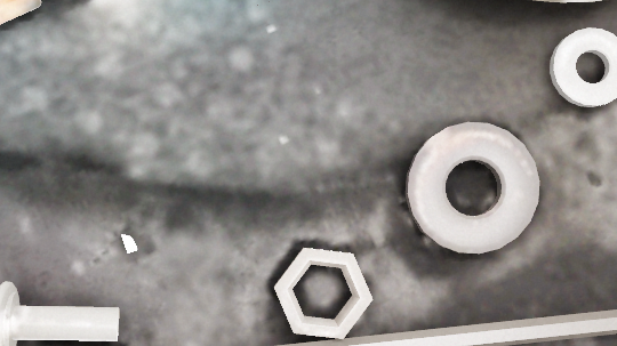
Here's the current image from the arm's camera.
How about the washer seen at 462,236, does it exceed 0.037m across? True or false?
false
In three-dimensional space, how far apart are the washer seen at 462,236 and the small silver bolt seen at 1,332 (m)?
0.068m
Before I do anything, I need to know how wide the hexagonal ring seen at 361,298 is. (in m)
0.014m
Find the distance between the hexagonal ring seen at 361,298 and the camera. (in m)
0.113m
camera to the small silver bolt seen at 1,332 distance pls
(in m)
0.107m
